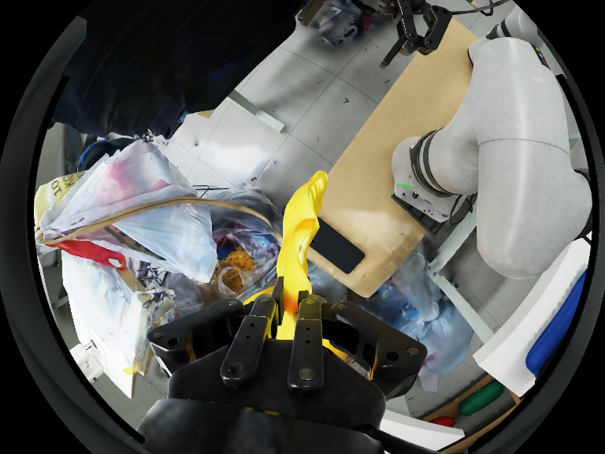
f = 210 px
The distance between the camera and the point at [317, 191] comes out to 8.6 inches.
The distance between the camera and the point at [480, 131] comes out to 5.6 inches.
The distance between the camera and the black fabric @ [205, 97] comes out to 10.1 inches.
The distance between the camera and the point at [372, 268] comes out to 22.0 inches.
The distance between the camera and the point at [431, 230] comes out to 19.1 inches.
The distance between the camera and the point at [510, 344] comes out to 10.9 inches.
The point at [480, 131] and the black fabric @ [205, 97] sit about 14.0 inches from each other.
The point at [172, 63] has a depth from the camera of 6.6 inches.
